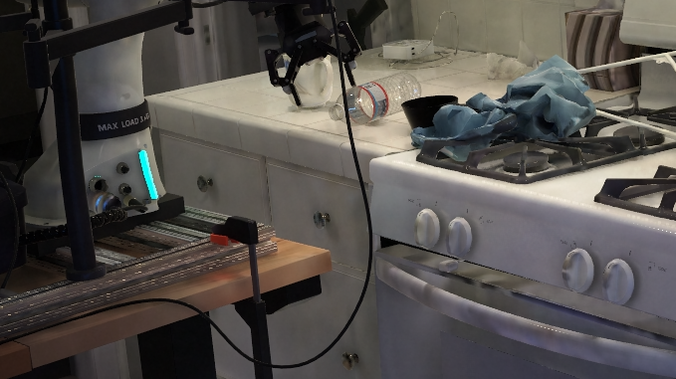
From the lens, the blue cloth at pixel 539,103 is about 2.68 meters away.
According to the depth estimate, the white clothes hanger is 2.80 meters from the camera.
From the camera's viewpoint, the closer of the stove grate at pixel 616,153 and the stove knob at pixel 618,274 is the stove knob.
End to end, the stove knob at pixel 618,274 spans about 0.06 meters.
